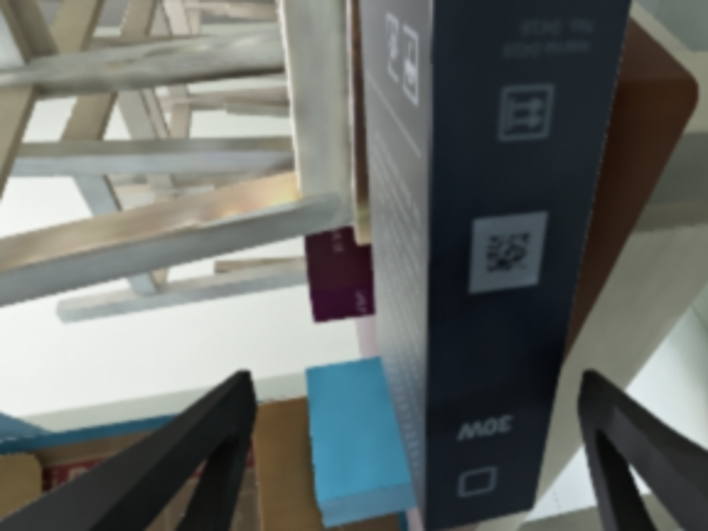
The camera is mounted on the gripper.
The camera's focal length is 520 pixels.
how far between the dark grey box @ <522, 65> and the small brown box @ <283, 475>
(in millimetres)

310 mm.

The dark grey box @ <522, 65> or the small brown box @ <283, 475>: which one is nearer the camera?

The dark grey box.

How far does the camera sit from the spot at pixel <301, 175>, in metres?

0.434 m.

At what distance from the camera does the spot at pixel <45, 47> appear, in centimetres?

67.1 cm.

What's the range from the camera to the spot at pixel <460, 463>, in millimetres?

143 mm.

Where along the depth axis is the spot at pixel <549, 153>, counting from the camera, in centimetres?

9.6 cm.

